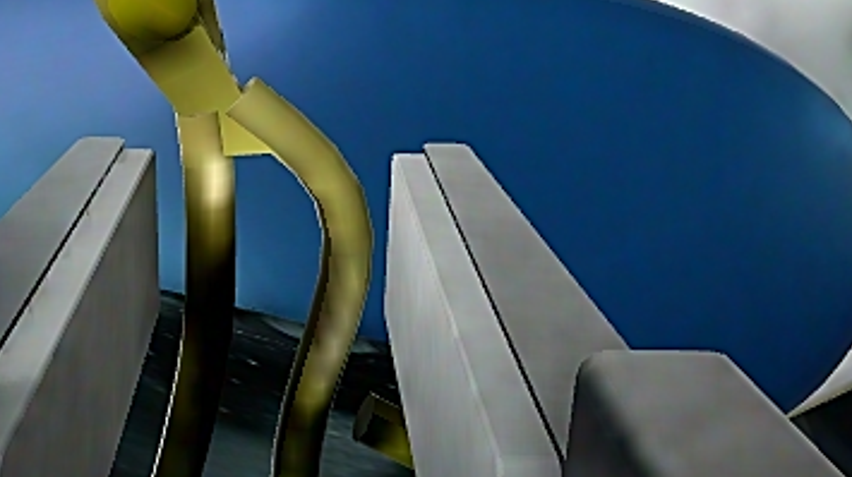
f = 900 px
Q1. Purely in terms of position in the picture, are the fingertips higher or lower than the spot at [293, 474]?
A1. higher

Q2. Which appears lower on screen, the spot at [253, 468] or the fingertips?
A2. the spot at [253, 468]

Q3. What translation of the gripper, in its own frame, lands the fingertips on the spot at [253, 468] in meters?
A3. 0.009 left, 0.107 down and 0.105 forward

